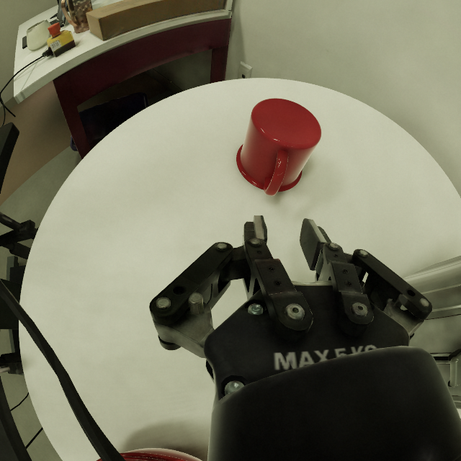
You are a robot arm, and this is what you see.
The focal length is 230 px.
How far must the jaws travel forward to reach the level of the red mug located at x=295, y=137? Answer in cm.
about 7.8 cm
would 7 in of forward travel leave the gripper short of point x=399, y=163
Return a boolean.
true
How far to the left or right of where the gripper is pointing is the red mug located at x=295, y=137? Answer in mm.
right 22 mm
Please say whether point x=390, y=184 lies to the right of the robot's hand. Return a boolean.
true
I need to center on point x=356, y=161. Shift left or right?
right
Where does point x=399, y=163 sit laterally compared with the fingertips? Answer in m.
right 0.275 m
